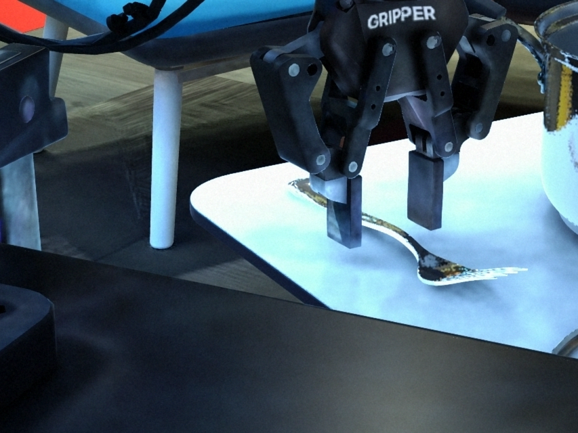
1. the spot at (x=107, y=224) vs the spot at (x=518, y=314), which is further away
spot at (x=107, y=224)
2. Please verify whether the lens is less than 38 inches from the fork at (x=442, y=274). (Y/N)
Y
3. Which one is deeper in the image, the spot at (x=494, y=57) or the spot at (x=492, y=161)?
spot at (x=492, y=161)
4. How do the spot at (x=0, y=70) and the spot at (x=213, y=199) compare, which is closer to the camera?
spot at (x=0, y=70)
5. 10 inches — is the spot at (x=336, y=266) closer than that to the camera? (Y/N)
N
